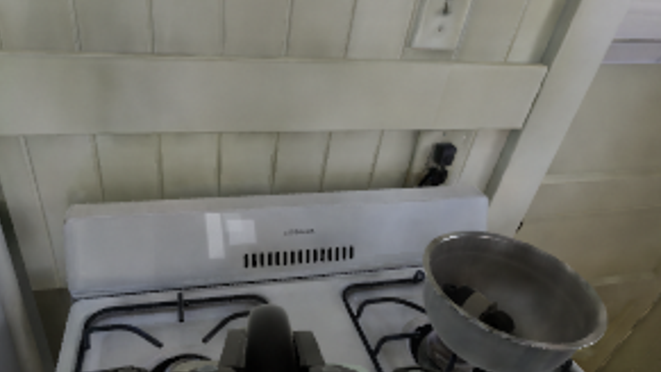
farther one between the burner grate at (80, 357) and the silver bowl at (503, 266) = The silver bowl.
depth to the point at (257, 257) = 0.567 m.
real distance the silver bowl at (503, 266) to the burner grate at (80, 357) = 0.514 m.
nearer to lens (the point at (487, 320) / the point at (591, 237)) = The point at (487, 320).
